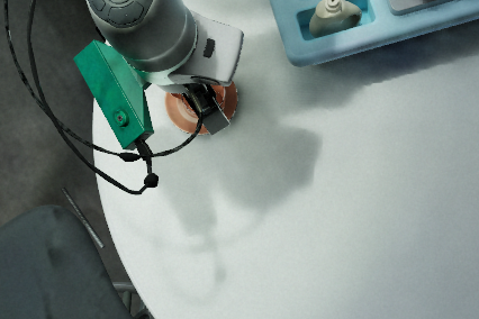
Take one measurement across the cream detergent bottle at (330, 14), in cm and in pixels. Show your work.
Physical size ≈ 6.1 cm
Edge pixels: (310, 20), (358, 7)
Size in pixels = √((358 − 310)² + (20 − 7)²) = 50 px
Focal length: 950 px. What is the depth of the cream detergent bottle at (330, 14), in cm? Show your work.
Distance = focal length × physical size / size in pixels = 950 × 6.1 / 50 = 115.9 cm
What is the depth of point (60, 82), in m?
2.54
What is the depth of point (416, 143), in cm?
121.6
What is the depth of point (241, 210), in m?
1.24
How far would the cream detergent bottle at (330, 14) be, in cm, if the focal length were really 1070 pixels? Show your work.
Distance = focal length × physical size / size in pixels = 1070 × 6.1 / 50 = 130.5 cm
